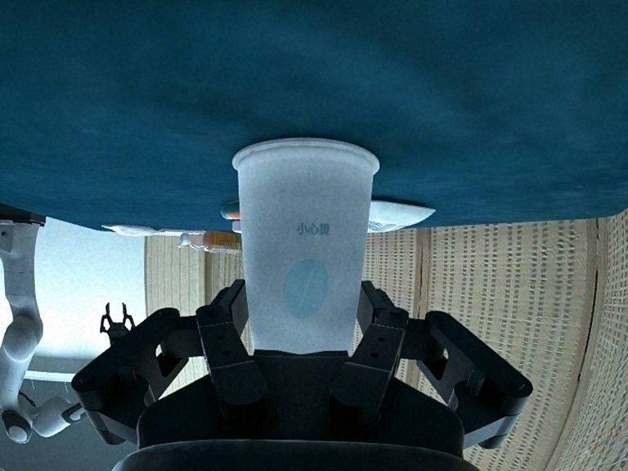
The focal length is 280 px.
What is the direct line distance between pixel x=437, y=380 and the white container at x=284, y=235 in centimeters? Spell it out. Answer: Eight centimetres
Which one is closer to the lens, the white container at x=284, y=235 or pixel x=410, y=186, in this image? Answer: The white container at x=284, y=235
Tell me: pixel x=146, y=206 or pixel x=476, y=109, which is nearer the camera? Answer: Pixel x=476, y=109
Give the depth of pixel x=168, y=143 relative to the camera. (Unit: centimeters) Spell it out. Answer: Eleven centimetres
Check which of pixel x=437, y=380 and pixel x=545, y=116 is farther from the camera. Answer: Pixel x=437, y=380
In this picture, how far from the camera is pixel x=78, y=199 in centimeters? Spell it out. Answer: Twenty-two centimetres
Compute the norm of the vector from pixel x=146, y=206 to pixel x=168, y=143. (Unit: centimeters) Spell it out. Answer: Twenty-three centimetres
